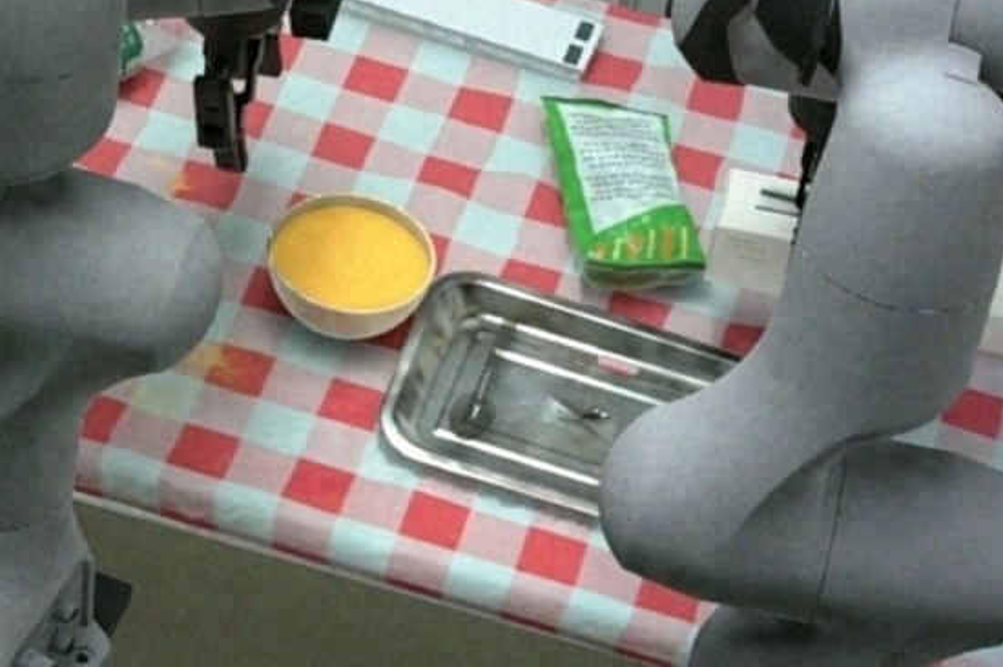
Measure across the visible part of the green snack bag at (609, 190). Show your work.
Actual size ≈ 8.5 cm
Edges: (563, 203), (676, 172)
Size in pixels = sqrt((676 - 563)^2 + (203 - 172)^2) = 117 px
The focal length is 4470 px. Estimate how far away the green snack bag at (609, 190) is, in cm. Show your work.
Distance = focal length * actual size / size in pixels = 4470 * 8.5 / 117 = 324.7 cm
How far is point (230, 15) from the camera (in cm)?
293.9
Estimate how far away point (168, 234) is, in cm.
256.0
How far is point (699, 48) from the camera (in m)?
2.769
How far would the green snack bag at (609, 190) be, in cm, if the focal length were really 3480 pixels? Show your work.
Distance = focal length * actual size / size in pixels = 3480 * 8.5 / 117 = 252.8 cm
